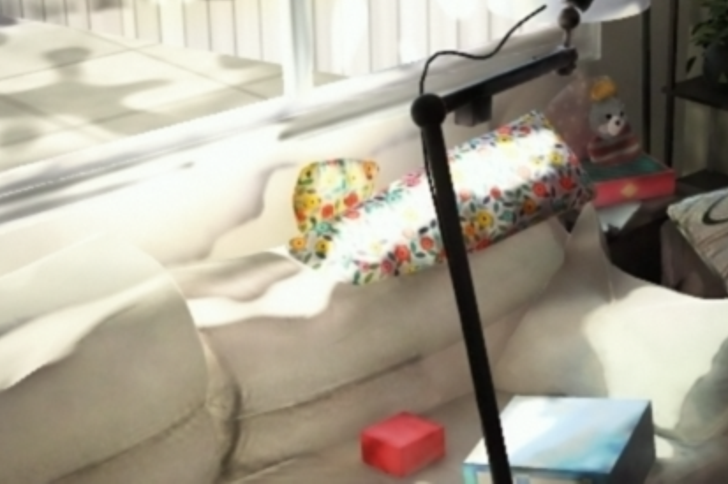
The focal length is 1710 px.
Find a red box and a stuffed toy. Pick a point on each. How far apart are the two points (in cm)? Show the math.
Red box: pixel (406, 453), depth ≈ 315.1 cm
Stuffed toy: pixel (607, 127), depth ≈ 388.6 cm
Offset across the image ≈ 77.7 cm
Depth offset = 388.6 - 315.1 = 73.5 cm
Total distance = √(offset across the image² + depth offset²) = √(77.7² + 73.5²) = 107.0 cm
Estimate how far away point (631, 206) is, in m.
3.914
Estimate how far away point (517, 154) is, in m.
3.631
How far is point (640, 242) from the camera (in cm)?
393.4
